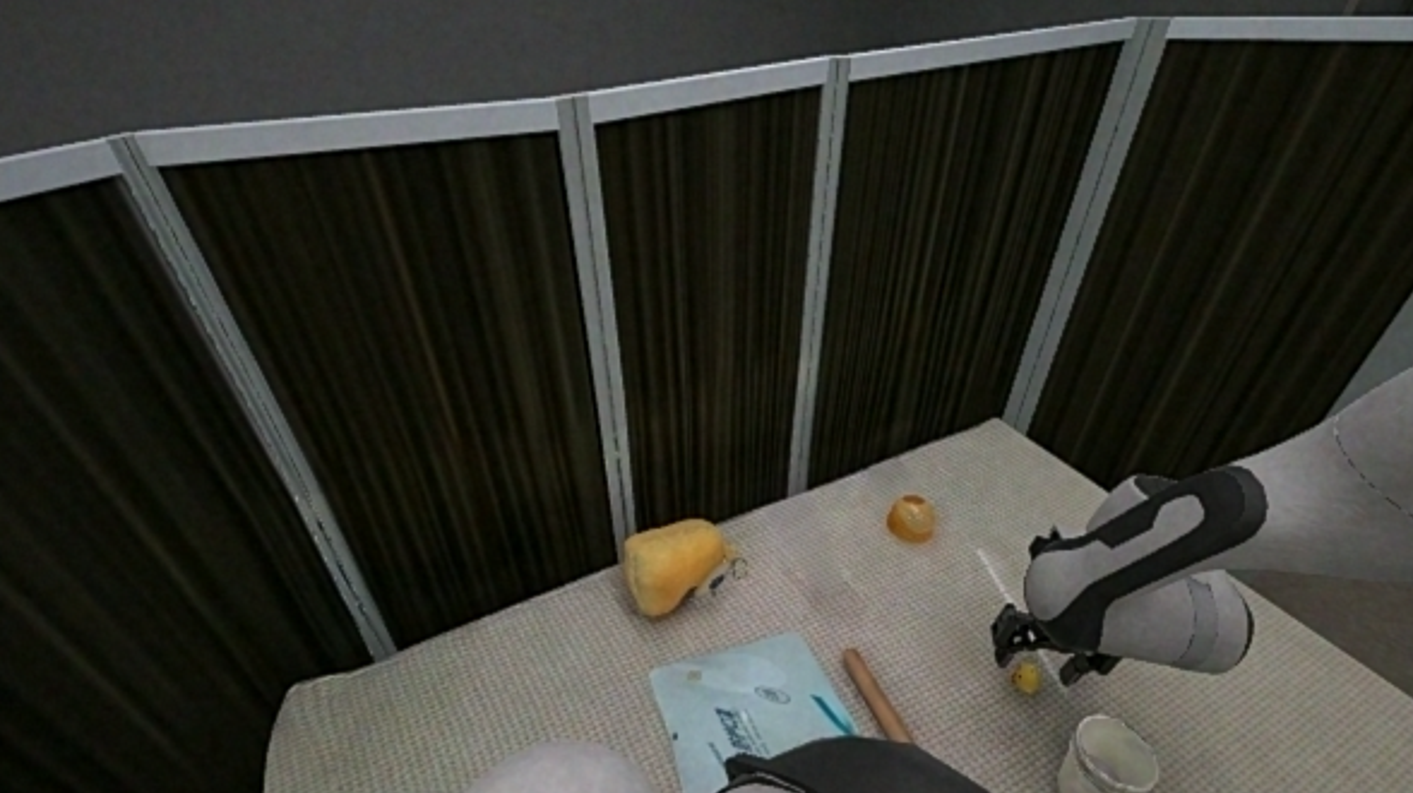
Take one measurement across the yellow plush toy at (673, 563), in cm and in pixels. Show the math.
Actual span ≈ 16.6 cm
Edges: (627, 582), (725, 543)
Span in the image = sqrt((725 - 627)^2 + (582 - 543)^2) = 105 px
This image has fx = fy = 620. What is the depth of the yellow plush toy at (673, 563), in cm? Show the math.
Distance = focal length * actual span / span in the image = 620 * 16.6 / 105 = 98.0 cm
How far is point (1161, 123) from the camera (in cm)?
116.6
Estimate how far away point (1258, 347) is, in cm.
129.7
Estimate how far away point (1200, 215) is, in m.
1.217
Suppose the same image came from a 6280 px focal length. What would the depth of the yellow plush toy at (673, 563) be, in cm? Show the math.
Distance = focal length * actual span / span in the image = 6280 * 16.6 / 105 = 992.8 cm
